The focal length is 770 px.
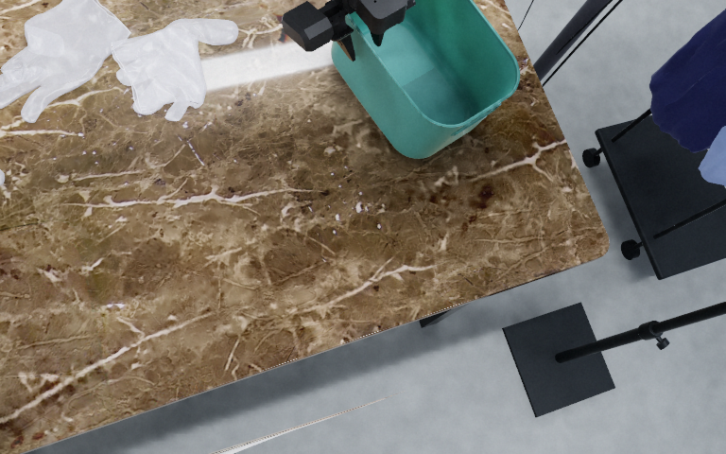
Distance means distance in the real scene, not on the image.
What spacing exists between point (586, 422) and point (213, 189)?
119.3 cm

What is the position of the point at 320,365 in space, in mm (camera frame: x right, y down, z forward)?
(-95, 314, 1736)

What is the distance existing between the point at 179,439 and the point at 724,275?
1.434 m

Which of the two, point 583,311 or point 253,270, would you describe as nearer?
point 253,270

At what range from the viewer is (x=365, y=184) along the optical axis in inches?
42.63

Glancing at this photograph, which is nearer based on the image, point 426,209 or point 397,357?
point 426,209

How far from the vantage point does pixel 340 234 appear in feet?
3.457

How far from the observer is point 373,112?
1.082m

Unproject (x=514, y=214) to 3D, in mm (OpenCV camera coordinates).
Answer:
(221, -19, 1116)

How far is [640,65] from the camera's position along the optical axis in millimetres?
2164

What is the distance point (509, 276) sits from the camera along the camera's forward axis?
1085 millimetres

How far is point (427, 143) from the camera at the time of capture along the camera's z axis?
3.387 feet

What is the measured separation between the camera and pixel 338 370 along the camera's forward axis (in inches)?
68.55

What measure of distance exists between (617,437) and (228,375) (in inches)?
47.25

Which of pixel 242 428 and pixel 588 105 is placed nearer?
pixel 242 428

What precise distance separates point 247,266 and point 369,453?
83.7 cm

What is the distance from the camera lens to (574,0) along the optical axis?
2.186 metres

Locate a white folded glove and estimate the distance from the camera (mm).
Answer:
(175, 52), 1063 mm
